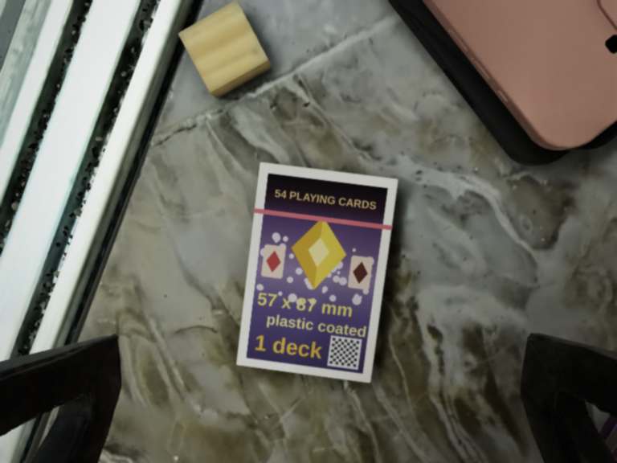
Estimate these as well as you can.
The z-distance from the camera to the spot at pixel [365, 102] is 22.7 cm.
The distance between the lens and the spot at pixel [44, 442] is 9.4 cm.
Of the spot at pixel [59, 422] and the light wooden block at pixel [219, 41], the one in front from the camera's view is the spot at pixel [59, 422].
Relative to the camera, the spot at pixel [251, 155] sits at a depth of 23.1 cm.
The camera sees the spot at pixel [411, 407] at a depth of 23.4 cm.
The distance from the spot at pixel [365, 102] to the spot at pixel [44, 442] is 18.4 cm.
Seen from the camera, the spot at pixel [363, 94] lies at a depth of 22.6 cm.
